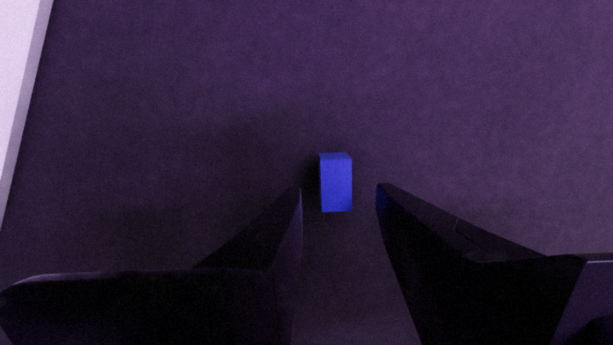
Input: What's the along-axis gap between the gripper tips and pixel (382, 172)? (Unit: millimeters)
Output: 35
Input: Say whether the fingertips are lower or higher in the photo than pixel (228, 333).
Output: higher
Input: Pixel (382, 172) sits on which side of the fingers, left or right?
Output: right
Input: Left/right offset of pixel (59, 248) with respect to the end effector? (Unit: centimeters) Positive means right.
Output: -13.4
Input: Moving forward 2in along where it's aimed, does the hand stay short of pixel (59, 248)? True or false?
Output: false
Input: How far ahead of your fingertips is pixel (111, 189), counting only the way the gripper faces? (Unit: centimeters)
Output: 3.3
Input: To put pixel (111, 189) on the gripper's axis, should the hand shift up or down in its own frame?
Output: down
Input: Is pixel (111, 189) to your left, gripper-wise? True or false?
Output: true
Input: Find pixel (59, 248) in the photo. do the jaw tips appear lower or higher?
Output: higher
